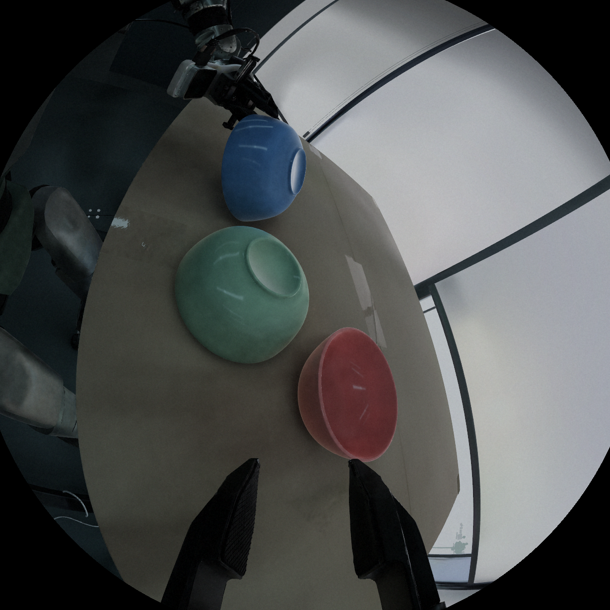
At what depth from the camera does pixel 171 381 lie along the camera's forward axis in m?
0.141

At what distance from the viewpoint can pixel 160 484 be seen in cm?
9.9

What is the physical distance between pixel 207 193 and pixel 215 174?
0.155ft

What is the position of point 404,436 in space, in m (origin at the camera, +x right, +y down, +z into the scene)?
(0.172, 0.227, 0.327)

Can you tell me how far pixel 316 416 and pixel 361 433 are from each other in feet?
0.333

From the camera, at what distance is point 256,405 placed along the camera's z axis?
182 millimetres

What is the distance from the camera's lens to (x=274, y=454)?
0.558ft

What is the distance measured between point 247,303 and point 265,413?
0.100 meters

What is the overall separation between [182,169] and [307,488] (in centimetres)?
37.9

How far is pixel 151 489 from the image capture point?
3.64 inches

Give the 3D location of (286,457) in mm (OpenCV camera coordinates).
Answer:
(-18, 138, 176)

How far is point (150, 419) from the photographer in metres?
0.118

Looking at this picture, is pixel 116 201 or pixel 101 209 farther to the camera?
pixel 116 201

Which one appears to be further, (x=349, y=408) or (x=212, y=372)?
(x=349, y=408)

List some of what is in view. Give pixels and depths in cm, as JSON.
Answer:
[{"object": "pink bowl", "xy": [362, 375], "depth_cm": 26.5}, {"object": "blue bowl", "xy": [275, 149], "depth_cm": 18.1}, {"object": "green bowl", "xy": [250, 285], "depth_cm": 16.1}]

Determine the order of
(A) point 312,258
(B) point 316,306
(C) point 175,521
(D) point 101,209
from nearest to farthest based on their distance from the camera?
(C) point 175,521 → (B) point 316,306 → (A) point 312,258 → (D) point 101,209

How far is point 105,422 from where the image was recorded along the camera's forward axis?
94 mm

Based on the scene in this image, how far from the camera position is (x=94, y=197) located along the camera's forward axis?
2.320 feet
